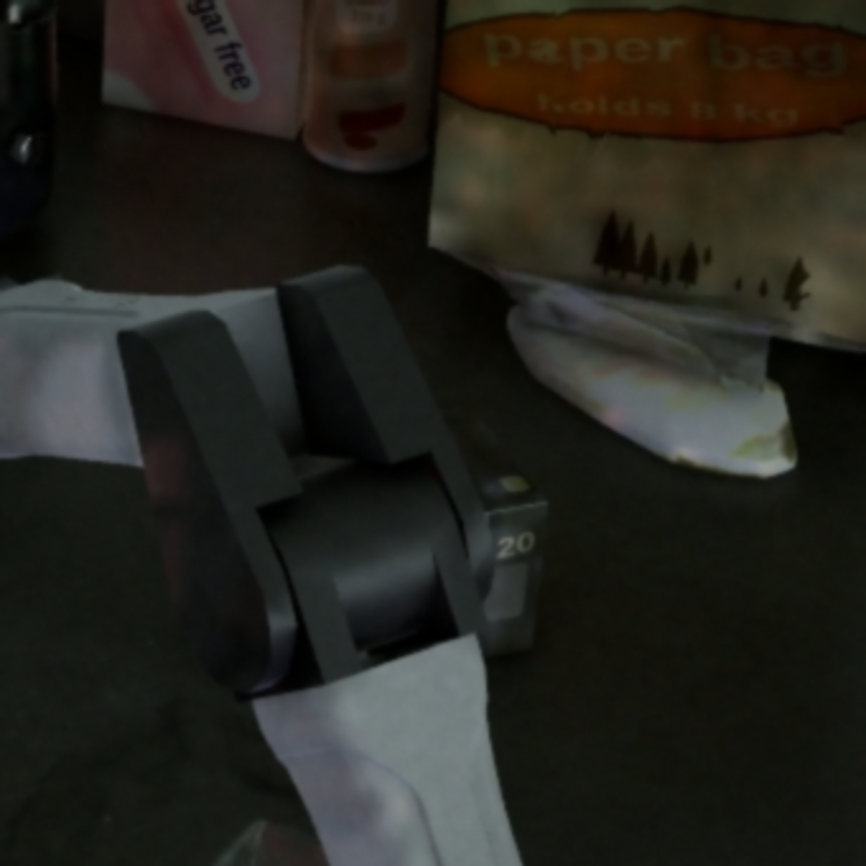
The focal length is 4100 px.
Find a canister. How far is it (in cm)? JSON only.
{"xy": [352, 131], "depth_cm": 231.1}
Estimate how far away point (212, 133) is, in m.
2.361
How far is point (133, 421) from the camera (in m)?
1.402
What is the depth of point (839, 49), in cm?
200.6
